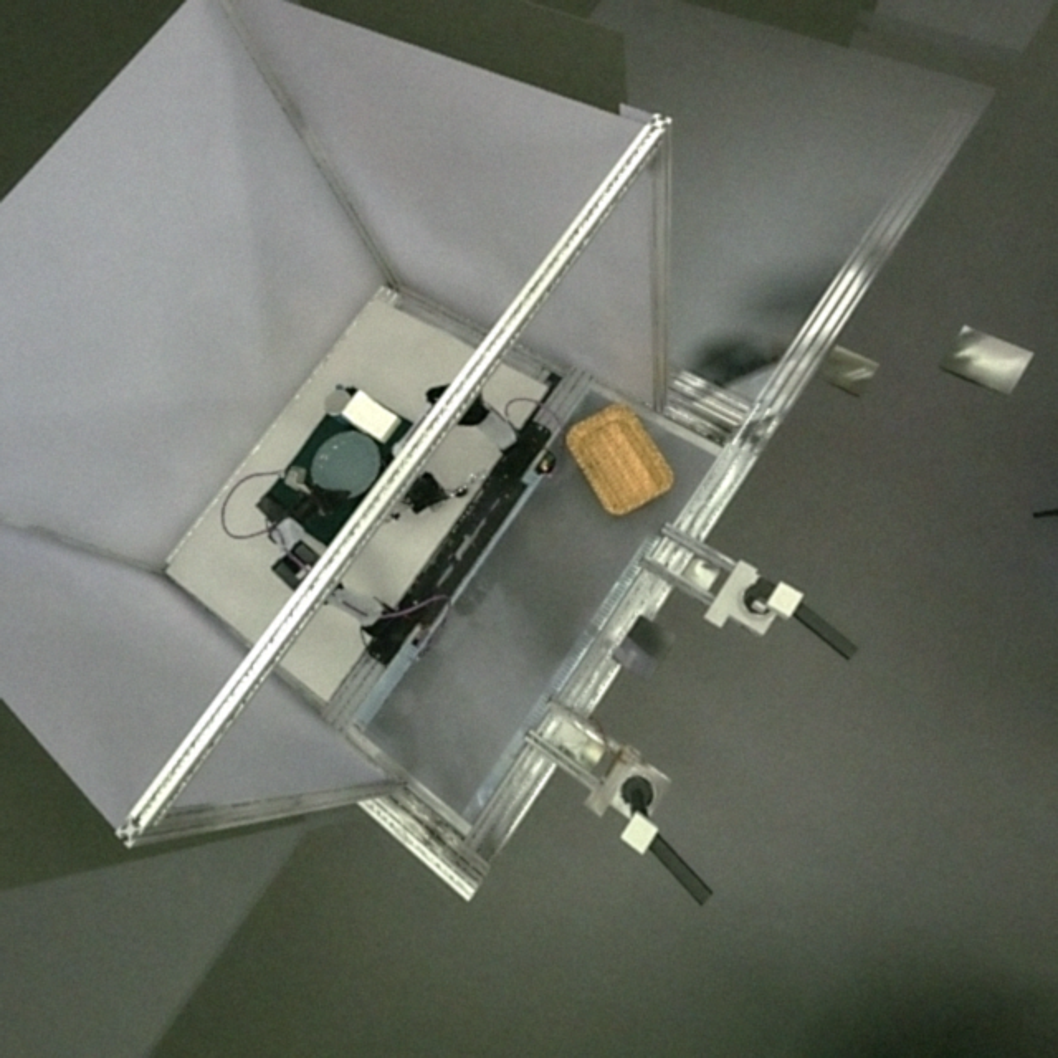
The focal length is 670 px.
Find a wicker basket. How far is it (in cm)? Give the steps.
Location: (627, 448)
Endpoints: (587, 478), (651, 439)
Size in the image = √((651 - 587)² + (478 - 439)²) = 75 px
Actual size ≈ 20.5 cm
Distance from the camera = focal length · actual size / size in the image = 670 · 20.5 / 75 = 183.1 cm
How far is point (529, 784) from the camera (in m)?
1.666
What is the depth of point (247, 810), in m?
1.057
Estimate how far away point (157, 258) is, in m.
1.581
